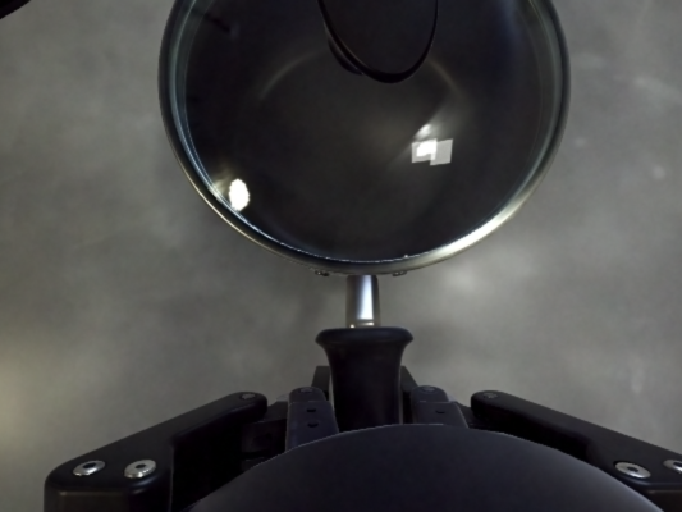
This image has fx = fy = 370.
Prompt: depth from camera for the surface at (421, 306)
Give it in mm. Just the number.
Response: 223

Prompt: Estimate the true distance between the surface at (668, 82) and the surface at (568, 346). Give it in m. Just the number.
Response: 0.188

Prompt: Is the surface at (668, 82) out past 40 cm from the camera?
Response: no

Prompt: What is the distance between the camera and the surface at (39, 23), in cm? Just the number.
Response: 24.3

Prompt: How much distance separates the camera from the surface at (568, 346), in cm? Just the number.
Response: 22.1

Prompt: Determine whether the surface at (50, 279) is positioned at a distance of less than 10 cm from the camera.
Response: no

